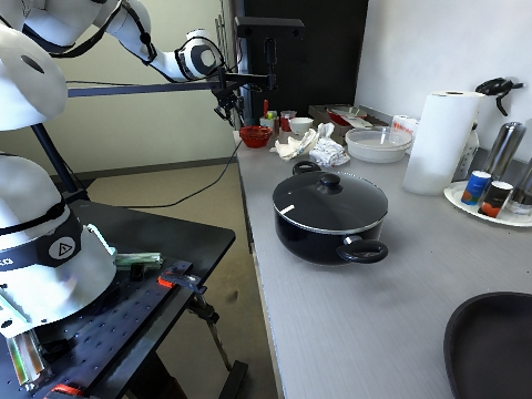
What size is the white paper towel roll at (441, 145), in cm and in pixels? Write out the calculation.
True size ~ 28.9 cm
Edge pixels: (427, 194), (457, 91)
Size in the image = sqrt((457 - 427)**2 + (194 - 91)**2) = 107 px
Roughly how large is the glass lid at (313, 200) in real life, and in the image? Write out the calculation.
True size ~ 24.2 cm
Edge pixels: (271, 196), (389, 208)
Size in the image = sqrt((389 - 271)**2 + (208 - 196)**2) = 119 px
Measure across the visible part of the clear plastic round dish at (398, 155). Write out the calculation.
True size ~ 21.6 cm
Edge pixels: (348, 150), (404, 153)
Size in the image = sqrt((404 - 348)**2 + (153 - 150)**2) = 56 px
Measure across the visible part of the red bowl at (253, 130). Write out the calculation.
True size ~ 15.7 cm
Edge pixels: (238, 130), (271, 130)
Size in the image = 271 - 238 = 33 px
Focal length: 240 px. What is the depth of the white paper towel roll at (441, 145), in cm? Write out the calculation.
Distance = focal length * true size / size in the image = 240 * 28.9 / 107 = 64.8 cm
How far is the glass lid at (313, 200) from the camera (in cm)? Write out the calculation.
Distance = focal length * true size / size in the image = 240 * 24.2 / 119 = 48.8 cm
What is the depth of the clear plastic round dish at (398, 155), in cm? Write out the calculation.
Distance = focal length * true size / size in the image = 240 * 21.6 / 56 = 92.6 cm
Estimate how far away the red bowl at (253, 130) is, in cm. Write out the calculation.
Distance = focal length * true size / size in the image = 240 * 15.7 / 33 = 114.2 cm
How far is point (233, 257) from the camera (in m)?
1.780
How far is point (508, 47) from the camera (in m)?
0.689
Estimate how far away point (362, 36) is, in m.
1.344
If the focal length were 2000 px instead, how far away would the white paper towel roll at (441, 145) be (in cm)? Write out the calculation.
Distance = focal length * true size / size in the image = 2000 * 28.9 / 107 = 540.2 cm
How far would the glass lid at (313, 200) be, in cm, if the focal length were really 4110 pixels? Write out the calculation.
Distance = focal length * true size / size in the image = 4110 * 24.2 / 119 = 835.8 cm
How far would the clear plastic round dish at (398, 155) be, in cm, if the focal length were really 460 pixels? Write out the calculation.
Distance = focal length * true size / size in the image = 460 * 21.6 / 56 = 177.4 cm
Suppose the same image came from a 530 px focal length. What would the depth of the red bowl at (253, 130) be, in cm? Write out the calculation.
Distance = focal length * true size / size in the image = 530 * 15.7 / 33 = 252.2 cm
